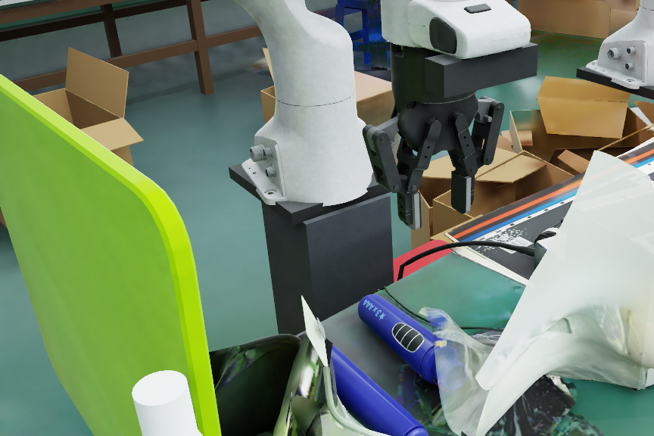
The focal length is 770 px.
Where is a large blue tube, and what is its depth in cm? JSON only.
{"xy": [390, 329], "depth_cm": 75.2}
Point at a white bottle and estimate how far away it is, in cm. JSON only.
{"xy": [152, 403], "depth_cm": 33.2}
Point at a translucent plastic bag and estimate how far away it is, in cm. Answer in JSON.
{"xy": [613, 261], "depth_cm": 53.7}
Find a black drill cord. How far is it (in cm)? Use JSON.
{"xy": [455, 244], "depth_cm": 95.1}
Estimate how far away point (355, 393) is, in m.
0.676
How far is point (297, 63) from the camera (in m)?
0.984
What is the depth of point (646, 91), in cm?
143.7
